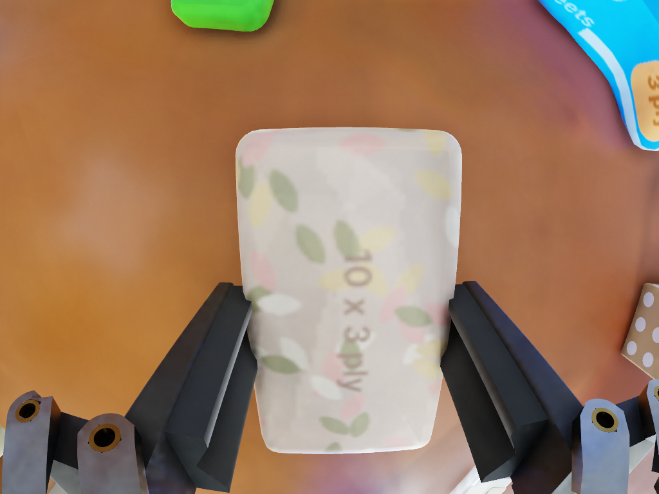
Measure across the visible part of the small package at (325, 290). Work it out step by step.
Actual size ≈ 5.8 cm
Opposite edges: (243, 290), (454, 290)
Size in the image = 454 − 243 = 211 px
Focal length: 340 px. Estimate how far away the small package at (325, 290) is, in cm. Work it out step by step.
Depth = focal length × actual size ÷ size in the image = 340 × 5.8 ÷ 211 = 9.3 cm
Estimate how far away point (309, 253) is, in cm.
8.5
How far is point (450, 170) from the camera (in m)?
0.081
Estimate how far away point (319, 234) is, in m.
0.084
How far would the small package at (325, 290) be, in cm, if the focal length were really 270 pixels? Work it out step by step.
Depth = focal length × actual size ÷ size in the image = 270 × 5.8 ÷ 211 = 7.4 cm
